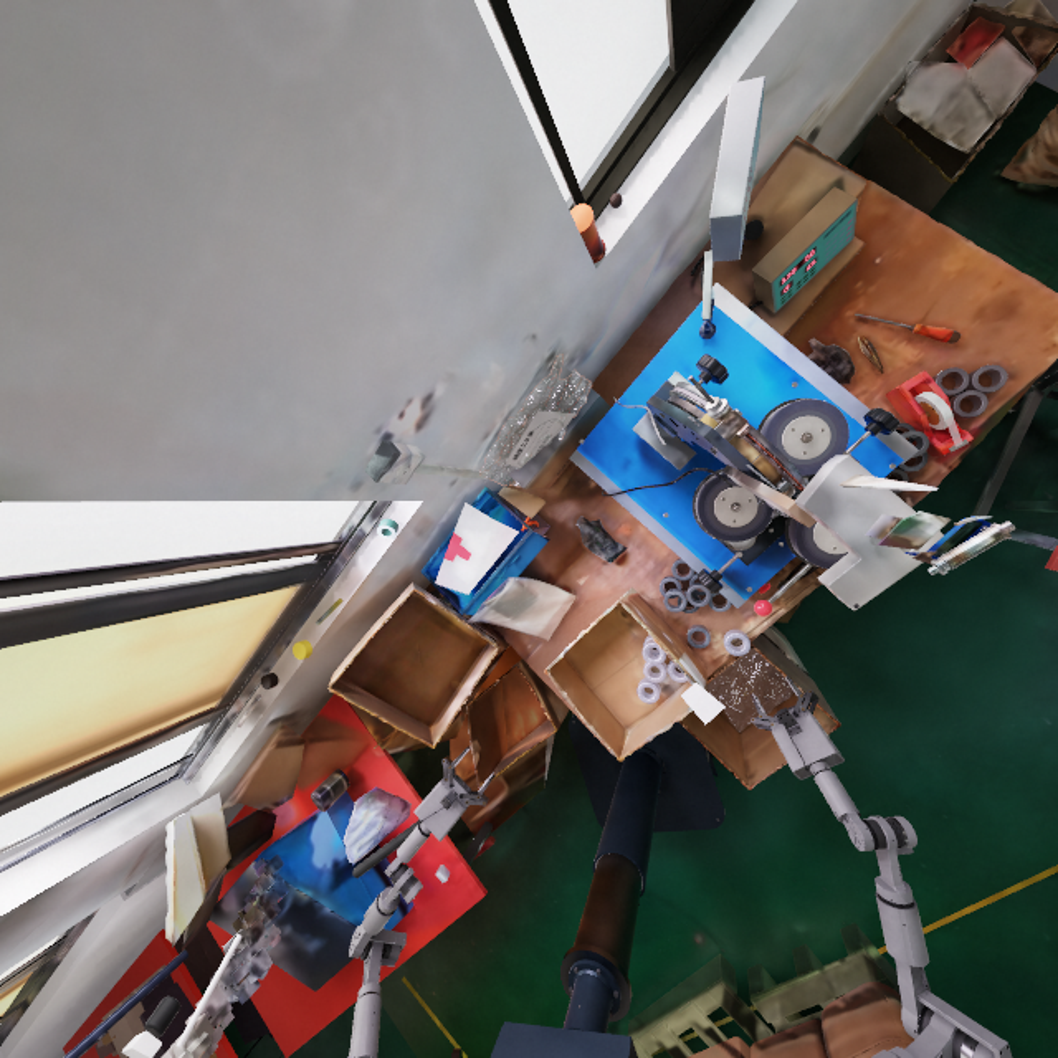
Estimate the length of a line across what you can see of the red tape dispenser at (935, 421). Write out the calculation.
True span ≈ 18.6 cm
Edge pixels: (905, 381), (956, 449)
Apparent span = √((956 − 905)² + (449 − 381)²) = 85 px
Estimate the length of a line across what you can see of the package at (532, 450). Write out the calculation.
True span ≈ 38.1 cm
Edge pixels: (502, 495), (584, 376)
Apparent span = √((584 − 502)² + (495 − 376)²) = 145 px
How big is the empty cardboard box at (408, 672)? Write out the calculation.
True span ≈ 34.9 cm
Edge pixels: (378, 718), (452, 608)
Apparent span = √((452 − 378)² + (718 − 608)²) = 133 px
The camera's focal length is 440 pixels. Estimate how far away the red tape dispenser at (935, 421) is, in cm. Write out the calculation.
Distance from the camera = focal length × true span / apparent span = 440 × 18.6 / 85 = 96.3 cm
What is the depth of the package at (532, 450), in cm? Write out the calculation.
Distance from the camera = focal length × true span / apparent span = 440 × 38.1 / 145 = 115.6 cm
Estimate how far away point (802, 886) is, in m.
1.873
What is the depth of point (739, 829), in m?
1.949
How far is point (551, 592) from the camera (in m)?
1.340
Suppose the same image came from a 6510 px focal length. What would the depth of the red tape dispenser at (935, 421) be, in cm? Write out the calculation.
Distance from the camera = focal length × true span / apparent span = 6510 × 18.6 / 85 = 1424.5 cm
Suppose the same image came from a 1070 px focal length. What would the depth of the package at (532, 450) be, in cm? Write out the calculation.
Distance from the camera = focal length × true span / apparent span = 1070 × 38.1 / 145 = 281.2 cm
